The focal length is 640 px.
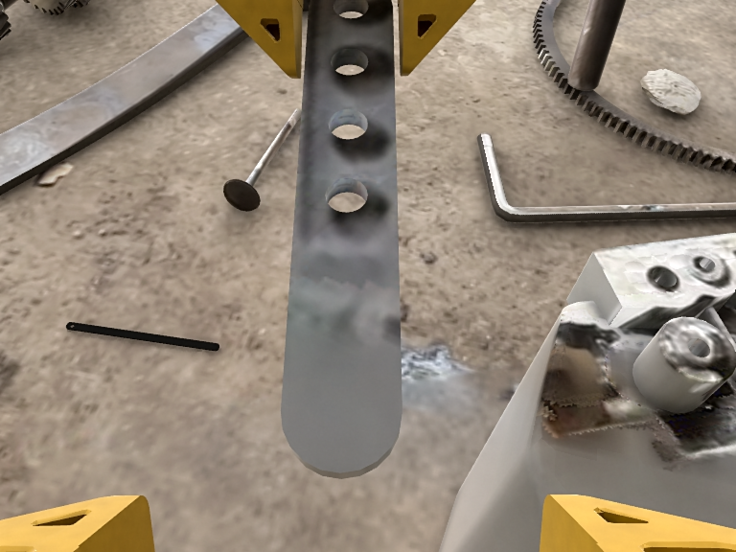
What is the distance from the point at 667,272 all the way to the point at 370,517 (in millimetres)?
265

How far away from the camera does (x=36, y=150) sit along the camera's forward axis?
1.985ft

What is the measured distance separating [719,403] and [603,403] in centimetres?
4.7

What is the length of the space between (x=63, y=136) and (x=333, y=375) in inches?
23.16

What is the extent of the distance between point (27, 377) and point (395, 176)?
42.9cm

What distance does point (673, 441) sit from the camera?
235 millimetres

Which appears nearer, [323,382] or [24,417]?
[323,382]

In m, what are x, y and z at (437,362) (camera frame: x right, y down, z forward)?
(0.055, 0.069, 0.510)

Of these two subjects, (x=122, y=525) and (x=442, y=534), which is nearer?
(x=122, y=525)

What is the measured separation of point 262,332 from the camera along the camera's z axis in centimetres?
51.6

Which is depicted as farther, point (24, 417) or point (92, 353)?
point (92, 353)

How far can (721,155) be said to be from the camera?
2.183ft

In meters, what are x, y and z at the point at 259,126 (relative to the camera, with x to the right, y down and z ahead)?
(-0.113, -0.156, 0.665)

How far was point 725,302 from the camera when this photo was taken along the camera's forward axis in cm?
28.0

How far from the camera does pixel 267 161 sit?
0.614 metres

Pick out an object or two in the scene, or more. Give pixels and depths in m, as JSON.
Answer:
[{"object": "thin black strip", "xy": [128, 334], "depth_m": 0.503}, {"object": "leaf spring bar", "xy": [25, 157], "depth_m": 0.599}, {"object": "grey holed bar", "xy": [326, 371], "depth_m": 0.130}, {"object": "steel ring gear stand", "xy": [586, 74], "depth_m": 0.690}, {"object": "engine valve", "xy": [233, 194], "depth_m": 0.580}]

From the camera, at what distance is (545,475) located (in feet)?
0.732

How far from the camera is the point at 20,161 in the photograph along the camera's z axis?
59.5 cm
